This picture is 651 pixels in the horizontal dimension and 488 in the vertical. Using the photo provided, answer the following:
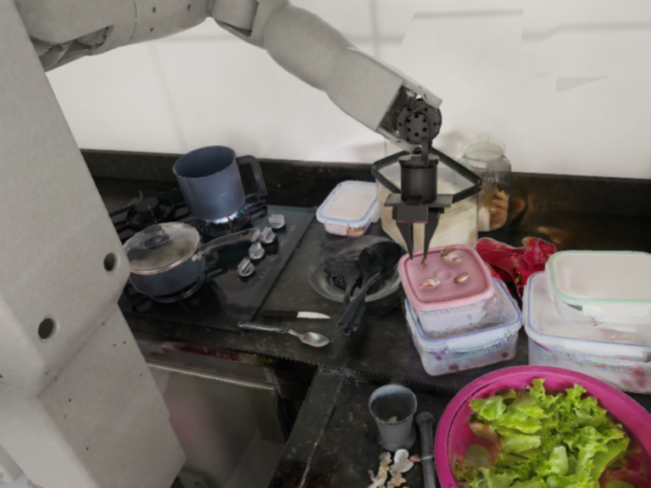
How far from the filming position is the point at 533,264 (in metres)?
1.088

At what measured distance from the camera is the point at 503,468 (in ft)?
2.641

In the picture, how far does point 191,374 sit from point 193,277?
0.657 feet

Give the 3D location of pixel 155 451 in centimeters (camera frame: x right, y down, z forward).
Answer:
(-28.8, 35.1, 97.7)

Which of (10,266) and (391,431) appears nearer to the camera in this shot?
(10,266)

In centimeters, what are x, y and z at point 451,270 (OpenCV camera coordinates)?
(20.8, 4.4, 95.1)

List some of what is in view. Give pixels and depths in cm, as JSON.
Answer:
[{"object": "grey container", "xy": [399, 402], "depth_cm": 92.9}, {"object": "dark saucepan", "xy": [181, 270], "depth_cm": 116.1}, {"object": "blue-grey pot", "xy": [213, 198], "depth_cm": 133.5}]

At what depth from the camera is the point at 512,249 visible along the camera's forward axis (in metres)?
1.112

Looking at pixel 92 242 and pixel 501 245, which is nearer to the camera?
pixel 92 242

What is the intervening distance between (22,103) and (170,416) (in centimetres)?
96.8

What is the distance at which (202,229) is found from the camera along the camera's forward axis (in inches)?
56.36

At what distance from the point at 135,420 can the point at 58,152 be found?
471mm

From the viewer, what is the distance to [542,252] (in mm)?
1051

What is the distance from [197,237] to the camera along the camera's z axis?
1203 millimetres

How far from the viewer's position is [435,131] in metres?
0.853

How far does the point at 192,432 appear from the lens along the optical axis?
1.396m

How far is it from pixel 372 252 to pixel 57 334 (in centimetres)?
70.9

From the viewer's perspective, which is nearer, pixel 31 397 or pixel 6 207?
pixel 6 207
